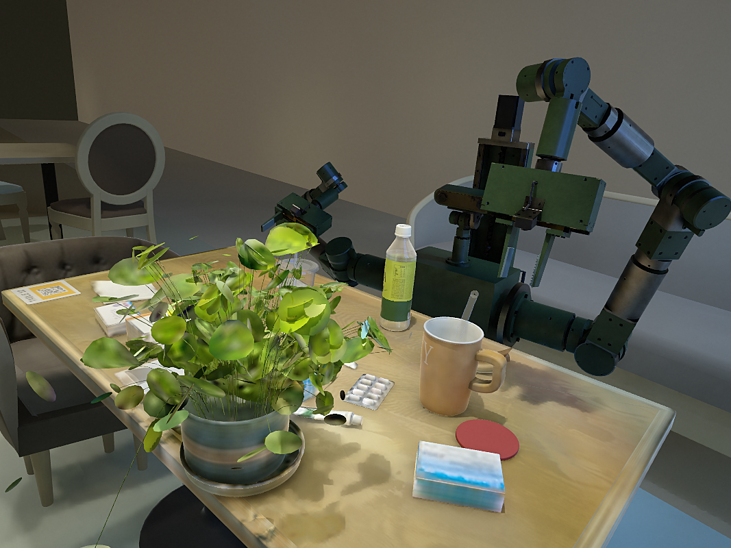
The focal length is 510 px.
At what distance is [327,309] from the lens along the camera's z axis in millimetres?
487

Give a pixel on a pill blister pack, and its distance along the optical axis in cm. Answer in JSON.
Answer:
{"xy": [364, 396], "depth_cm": 80.1}

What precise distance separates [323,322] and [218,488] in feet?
0.826

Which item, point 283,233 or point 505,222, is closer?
point 283,233

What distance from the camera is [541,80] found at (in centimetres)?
72.6

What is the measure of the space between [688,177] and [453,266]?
0.553 metres

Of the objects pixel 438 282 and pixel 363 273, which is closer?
pixel 438 282

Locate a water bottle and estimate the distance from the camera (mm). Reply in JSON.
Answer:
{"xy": [399, 270], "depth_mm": 995}

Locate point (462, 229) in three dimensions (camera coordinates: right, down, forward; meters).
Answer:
(0.240, -0.110, 1.266)

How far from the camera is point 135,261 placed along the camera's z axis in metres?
0.599

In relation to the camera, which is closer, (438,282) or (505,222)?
(505,222)

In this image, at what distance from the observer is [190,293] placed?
56.3 cm

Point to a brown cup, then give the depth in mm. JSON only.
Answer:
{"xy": [451, 390], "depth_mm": 750}

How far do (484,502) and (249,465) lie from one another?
0.275m

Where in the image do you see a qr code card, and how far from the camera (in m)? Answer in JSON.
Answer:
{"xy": [53, 292], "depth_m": 1.093}

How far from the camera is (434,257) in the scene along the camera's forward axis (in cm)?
133.6

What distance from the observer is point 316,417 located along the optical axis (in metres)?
0.726

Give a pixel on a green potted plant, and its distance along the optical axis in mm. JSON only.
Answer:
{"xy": [249, 409], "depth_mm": 591}

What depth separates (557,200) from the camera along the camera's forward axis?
704 mm

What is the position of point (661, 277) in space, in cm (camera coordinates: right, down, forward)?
(53.7, 0.6, 92.8)

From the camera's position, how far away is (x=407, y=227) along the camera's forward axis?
3.226ft

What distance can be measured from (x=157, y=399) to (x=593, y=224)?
0.604 m
